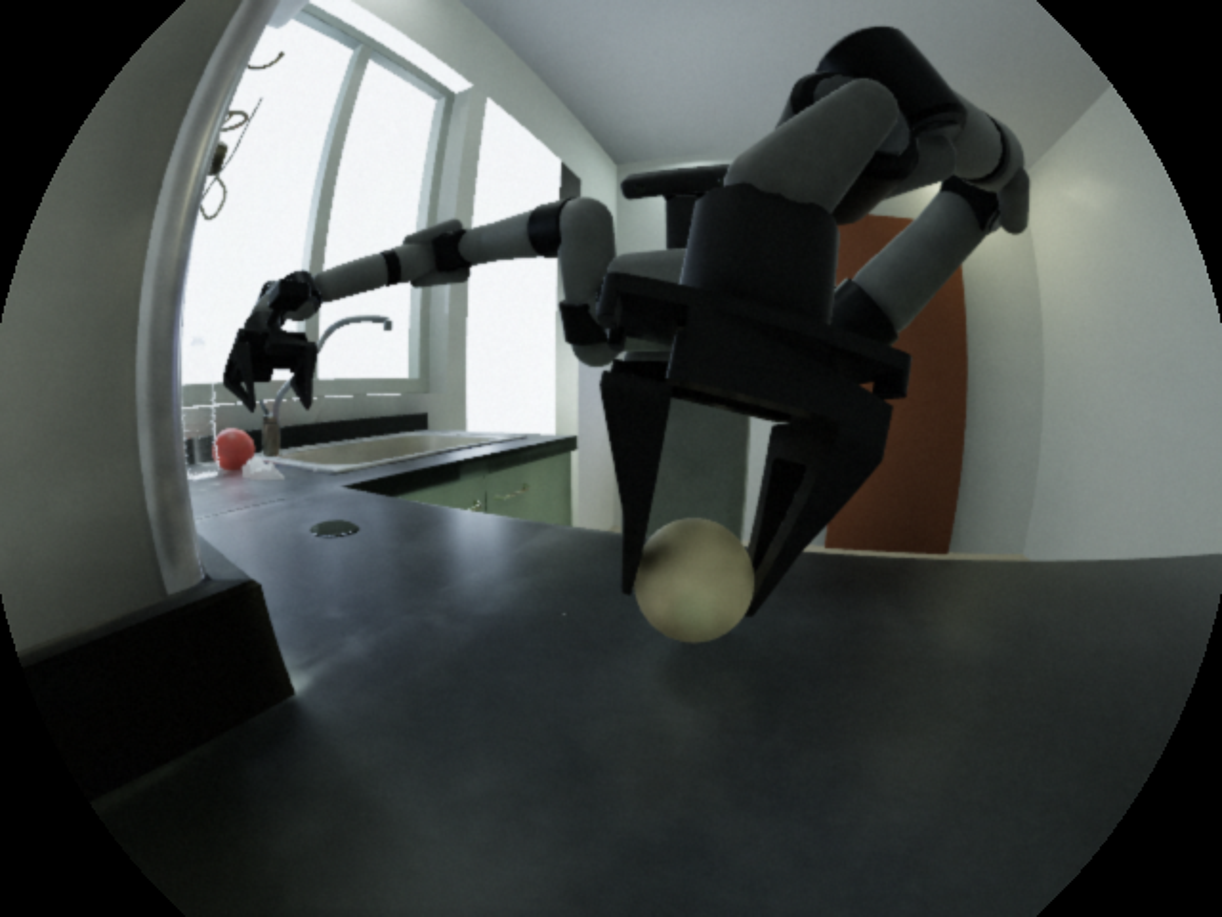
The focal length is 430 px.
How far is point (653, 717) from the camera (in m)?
0.12
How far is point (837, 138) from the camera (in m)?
0.10
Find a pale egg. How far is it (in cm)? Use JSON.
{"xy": [715, 589], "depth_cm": 12.7}
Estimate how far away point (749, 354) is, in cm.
11.4
